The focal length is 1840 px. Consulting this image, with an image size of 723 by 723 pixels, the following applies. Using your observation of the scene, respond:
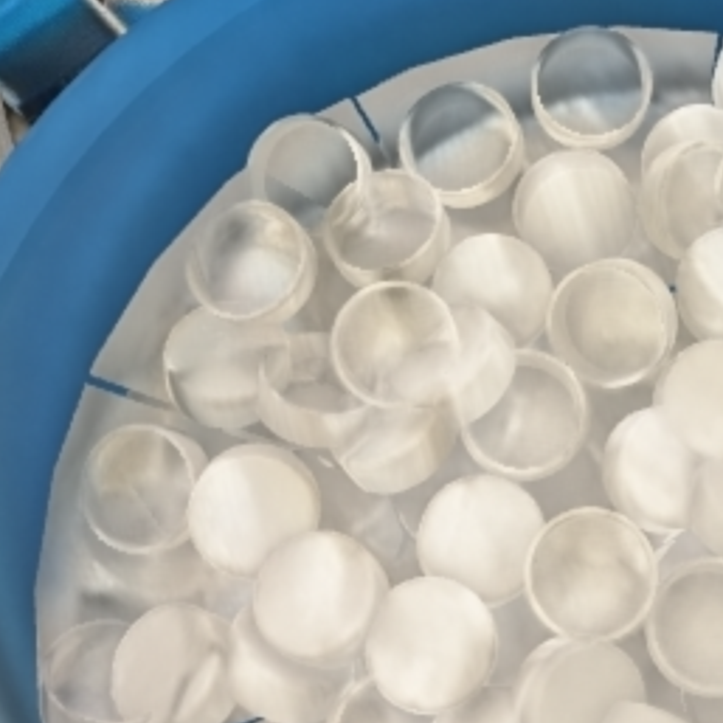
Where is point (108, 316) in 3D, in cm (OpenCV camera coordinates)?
(-6.1, -1.1, 45.5)

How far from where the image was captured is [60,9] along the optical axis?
20.65 inches

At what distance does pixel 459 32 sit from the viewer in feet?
1.51

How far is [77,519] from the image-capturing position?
44.2cm

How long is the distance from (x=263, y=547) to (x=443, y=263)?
7.9cm

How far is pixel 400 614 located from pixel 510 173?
0.356 ft

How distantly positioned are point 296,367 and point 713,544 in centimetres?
10.7

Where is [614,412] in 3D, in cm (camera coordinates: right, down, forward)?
(6.0, 1.2, 43.8)

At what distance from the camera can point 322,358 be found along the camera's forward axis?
1.467 feet

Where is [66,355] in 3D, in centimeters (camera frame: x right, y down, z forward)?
(-6.9, -0.2, 44.3)

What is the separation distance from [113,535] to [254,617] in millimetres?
40

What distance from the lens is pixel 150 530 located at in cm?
44.0

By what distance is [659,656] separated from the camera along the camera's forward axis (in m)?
0.41

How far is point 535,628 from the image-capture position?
0.43 meters

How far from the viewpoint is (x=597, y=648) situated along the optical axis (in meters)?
0.41

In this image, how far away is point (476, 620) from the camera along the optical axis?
41.2cm
